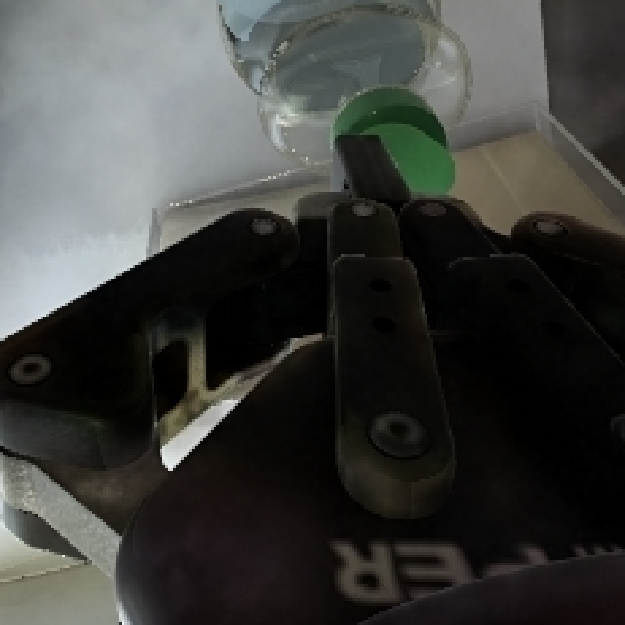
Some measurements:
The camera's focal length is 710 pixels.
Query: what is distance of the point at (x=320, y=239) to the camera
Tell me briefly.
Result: Close to 12.8 cm.
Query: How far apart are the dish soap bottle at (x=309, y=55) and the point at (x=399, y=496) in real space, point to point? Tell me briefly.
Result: About 15.5 cm apart.
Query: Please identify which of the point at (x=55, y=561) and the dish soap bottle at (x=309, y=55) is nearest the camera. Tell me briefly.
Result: The dish soap bottle at (x=309, y=55) is closer to the camera.
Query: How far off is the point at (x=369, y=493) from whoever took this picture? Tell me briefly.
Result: Its depth is about 7.5 cm.
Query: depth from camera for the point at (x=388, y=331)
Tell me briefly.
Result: About 9.1 cm from the camera.
